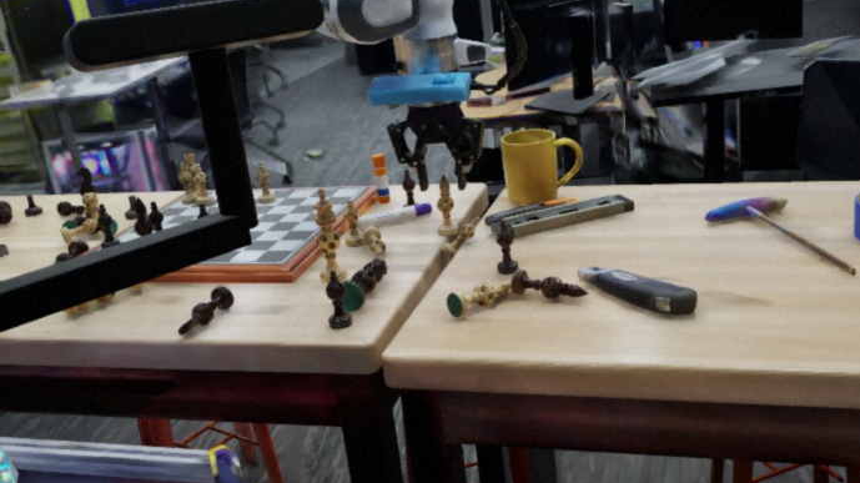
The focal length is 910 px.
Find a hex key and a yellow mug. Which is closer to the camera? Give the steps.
Hex key: at (724, 212), depth ≈ 126.2 cm
Yellow mug: at (538, 175), depth ≈ 140.1 cm
Compare the depths: 126.2 < 140.1
Answer: hex key
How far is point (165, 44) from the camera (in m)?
0.603
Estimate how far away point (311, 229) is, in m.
1.361
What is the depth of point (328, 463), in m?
2.571
